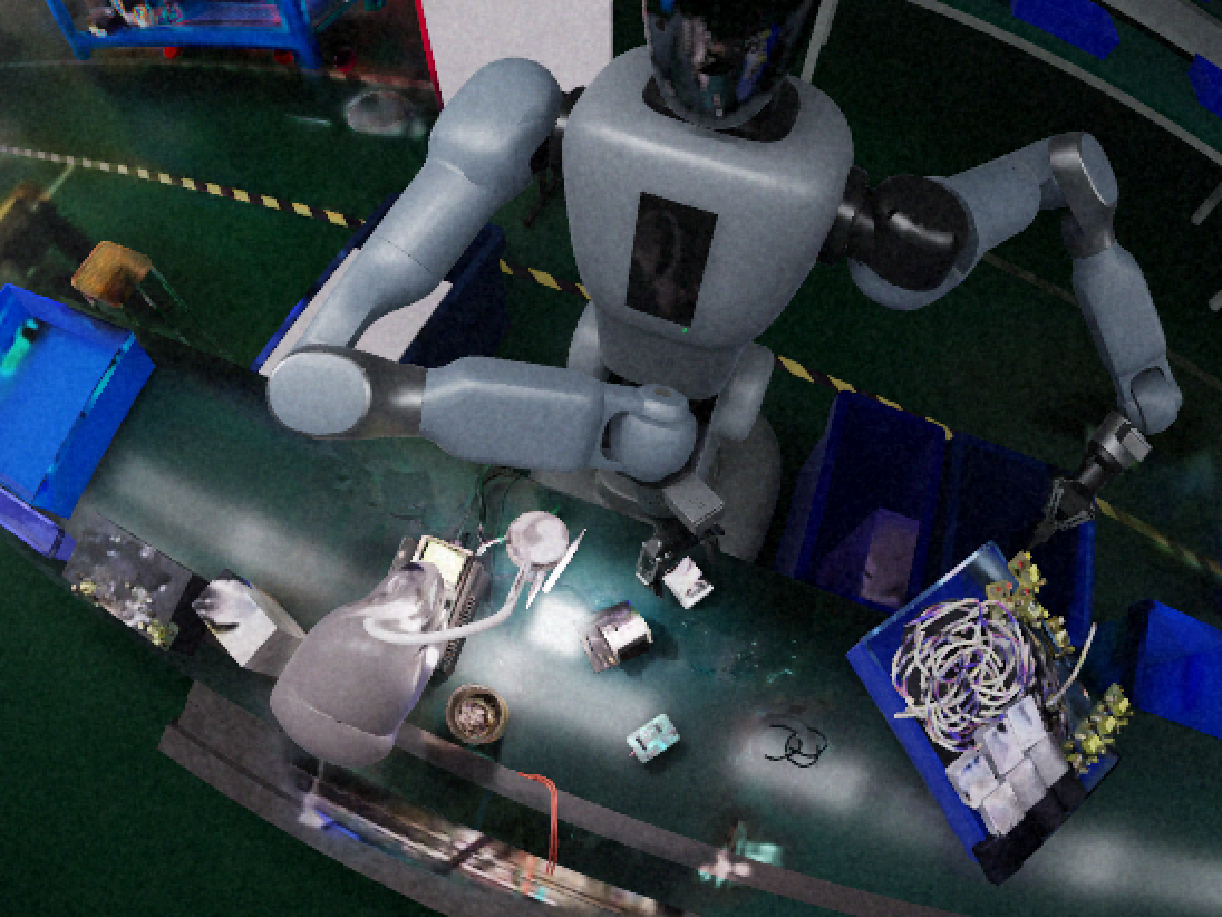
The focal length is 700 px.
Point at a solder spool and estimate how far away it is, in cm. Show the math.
Position in the image: (623, 632)
Edges: (604, 609), (626, 662)
Apparent span = √((626 − 604)² + (662 − 609)²) = 57 px
Real span ≈ 8.1 cm
Distance from the camera = focal length × real span ÷ apparent span = 700 × 8.1 ÷ 57 = 99.5 cm
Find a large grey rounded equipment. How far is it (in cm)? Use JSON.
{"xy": [366, 648], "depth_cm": 68.5}
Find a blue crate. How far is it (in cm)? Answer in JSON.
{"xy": [54, 411], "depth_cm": 108.1}
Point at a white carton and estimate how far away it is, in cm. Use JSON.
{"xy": [257, 632], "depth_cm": 80.6}
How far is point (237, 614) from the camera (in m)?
0.814
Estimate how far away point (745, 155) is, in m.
0.525
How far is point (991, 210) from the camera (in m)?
0.591
